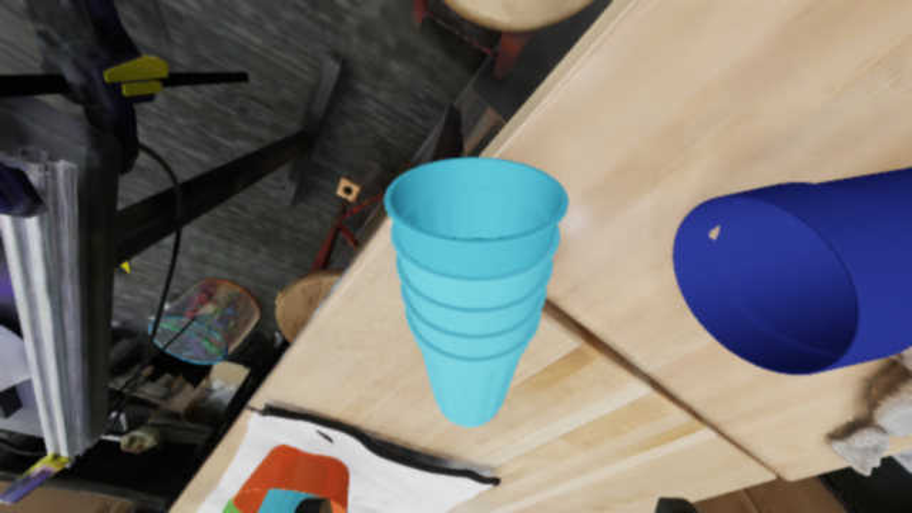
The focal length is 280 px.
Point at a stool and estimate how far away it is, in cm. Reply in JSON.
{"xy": [503, 16], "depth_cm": 35.5}
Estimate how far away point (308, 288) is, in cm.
61.9
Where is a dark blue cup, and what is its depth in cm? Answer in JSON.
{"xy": [832, 261], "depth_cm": 17.2}
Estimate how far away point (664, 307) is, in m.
0.210
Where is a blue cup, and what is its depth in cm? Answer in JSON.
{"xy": [489, 215], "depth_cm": 16.2}
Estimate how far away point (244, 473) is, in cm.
37.2
